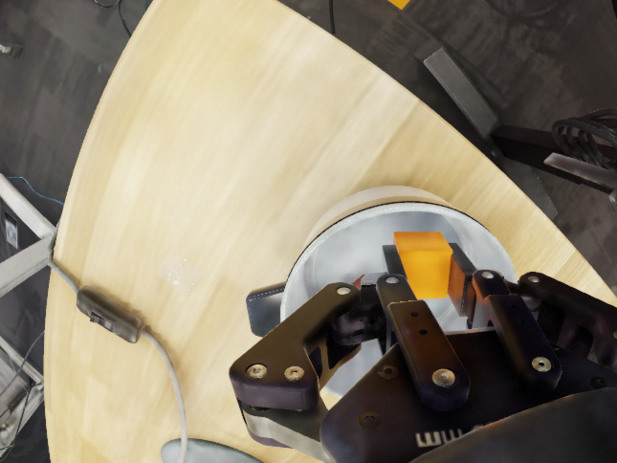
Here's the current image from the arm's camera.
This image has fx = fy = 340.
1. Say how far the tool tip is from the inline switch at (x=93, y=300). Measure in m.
about 0.244 meters
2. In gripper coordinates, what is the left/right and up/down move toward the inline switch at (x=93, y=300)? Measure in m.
0.239 meters to the left, then 0.047 meters down
